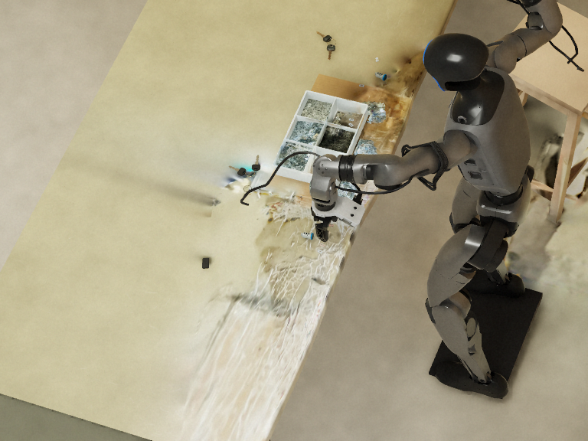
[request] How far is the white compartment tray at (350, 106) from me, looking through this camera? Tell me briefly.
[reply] That's 4.61m.
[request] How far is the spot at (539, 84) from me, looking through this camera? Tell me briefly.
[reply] That's 5.08m.
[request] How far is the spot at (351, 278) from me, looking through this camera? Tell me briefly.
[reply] That's 5.33m.
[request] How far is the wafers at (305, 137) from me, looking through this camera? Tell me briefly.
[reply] That's 4.56m.
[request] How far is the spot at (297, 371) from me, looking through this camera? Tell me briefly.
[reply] That's 4.24m.
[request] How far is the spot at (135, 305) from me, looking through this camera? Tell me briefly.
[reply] That's 4.37m.
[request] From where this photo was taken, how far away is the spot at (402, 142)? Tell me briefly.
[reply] Maybe 5.59m.
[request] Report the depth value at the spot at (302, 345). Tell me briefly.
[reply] It's about 4.27m away.
